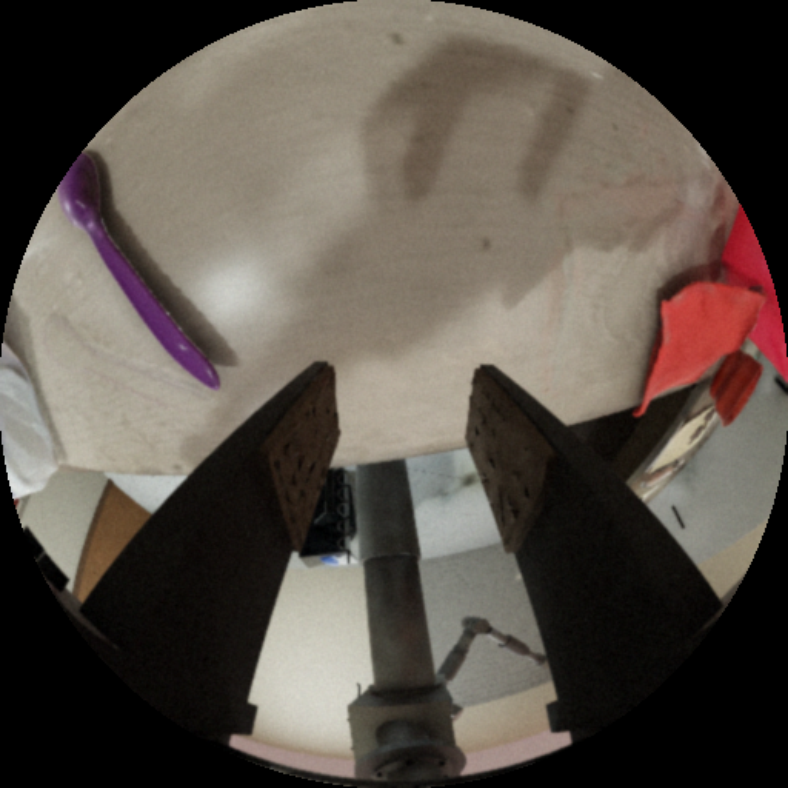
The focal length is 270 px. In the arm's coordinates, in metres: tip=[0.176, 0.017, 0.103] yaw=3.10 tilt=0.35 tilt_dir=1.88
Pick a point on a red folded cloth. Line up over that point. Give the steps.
Red folded cloth: at (687, 339)
Going straight down, the gripper lands at: (387, 318)
Error right in the picture ≈ 0.230 m
Error up in the picture ≈ 0.012 m, after correcting for the viewing angle (in raw pixels, the point is below the landing spot)
Picture right, in the arm's axes = (cos(yaw), sin(yaw)) = (cos(3.10), sin(3.10)) = (-0.999, 0.042)
Picture up, in the arm's axes = (-sin(yaw), cos(yaw)) = (-0.042, -0.999)
Move = error right × picture right + error up × picture up = 0.230 × (-0.999, 0.042) + 0.012 × (-0.042, -0.999) = (-0.230, -0.002) m
Target = tip + move = (0.176, 0.017) + (-0.230, -0.002) = (-0.054, 0.015) m
Length of the move = √((-0.230)² + (-0.002)²) = 0.230 m
Lined up already (within 0.02 m)? 0.230 ≥ 0.02, so no
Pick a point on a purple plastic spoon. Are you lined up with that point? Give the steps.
Purple plastic spoon: at (165, 334)
Going straight down, the gripper lands at: (387, 318)
Error right in the picture ≈ -0.111 m
Error up in the picture ≈ 0.012 m, after correcting for the viewing angle (in raw pixels, the point is below the landing spot)
Picture right, in the arm's axes = (cos(yaw), sin(yaw)) = (cos(3.10), sin(3.10)) = (-0.999, 0.042)
Picture up, in the arm's axes = (-sin(yaw), cos(yaw)) = (-0.042, -0.999)
Move = error right × picture right + error up × picture up = -0.111 × (-0.999, 0.042) + 0.012 × (-0.042, -0.999) = (0.110, -0.017) m
Target = tip + move = (0.176, 0.017) + (0.110, -0.017) = (0.286, 0.000) m
Length of the move = √(0.110² + (-0.017)²) = 0.111 m
Lined up (within 0.02 m)? 0.111 ≥ 0.02, so no
